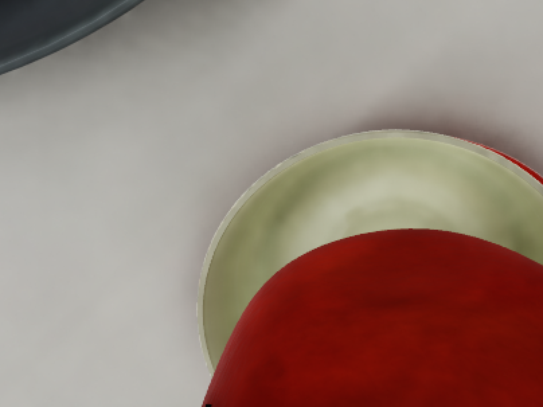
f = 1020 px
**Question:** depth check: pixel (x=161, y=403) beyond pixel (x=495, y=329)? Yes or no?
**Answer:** yes

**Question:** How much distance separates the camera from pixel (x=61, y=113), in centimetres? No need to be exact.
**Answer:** 24

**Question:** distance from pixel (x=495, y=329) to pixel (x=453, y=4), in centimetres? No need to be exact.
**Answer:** 11

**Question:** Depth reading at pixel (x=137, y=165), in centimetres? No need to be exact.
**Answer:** 24

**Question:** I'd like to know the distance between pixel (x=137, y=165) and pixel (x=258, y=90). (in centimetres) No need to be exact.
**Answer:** 3

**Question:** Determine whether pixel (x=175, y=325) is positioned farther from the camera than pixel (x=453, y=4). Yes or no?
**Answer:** yes

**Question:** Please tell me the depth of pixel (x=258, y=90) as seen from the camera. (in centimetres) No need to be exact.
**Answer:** 23

